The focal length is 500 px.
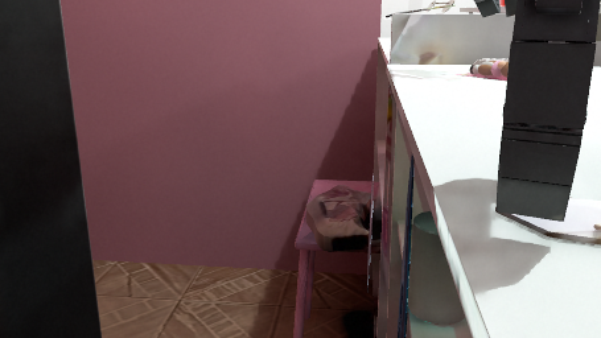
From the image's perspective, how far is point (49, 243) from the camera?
0.480 m

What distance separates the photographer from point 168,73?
2.000m

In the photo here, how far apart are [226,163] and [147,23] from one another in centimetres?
62.9

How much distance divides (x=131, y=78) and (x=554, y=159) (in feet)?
6.666

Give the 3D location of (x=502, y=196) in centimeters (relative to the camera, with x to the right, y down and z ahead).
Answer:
(8.2, 1.1, 20.5)

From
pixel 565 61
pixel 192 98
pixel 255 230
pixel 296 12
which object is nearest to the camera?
pixel 565 61

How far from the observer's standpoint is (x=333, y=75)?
1.920 m

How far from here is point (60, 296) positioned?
1.645 feet

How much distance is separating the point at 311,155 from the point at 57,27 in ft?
5.177

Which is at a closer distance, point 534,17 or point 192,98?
point 534,17

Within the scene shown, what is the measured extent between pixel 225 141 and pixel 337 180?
48.2 centimetres

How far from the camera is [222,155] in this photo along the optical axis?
2075 millimetres

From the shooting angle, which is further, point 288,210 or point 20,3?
point 288,210

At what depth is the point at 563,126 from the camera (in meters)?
0.174

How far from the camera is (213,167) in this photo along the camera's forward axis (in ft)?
6.877

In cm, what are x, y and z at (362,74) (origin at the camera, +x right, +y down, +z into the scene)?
(23.7, -36.1, 190.4)

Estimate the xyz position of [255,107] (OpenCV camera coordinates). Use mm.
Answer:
(-178, -245, 1997)

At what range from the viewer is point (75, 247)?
52.5 cm

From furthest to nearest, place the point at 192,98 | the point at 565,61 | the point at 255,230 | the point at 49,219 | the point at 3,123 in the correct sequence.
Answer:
the point at 255,230 → the point at 192,98 → the point at 49,219 → the point at 3,123 → the point at 565,61

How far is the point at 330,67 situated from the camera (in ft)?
6.273

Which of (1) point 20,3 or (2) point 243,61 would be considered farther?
(2) point 243,61

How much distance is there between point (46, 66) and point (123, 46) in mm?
1646

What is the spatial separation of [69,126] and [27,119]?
0.065 meters
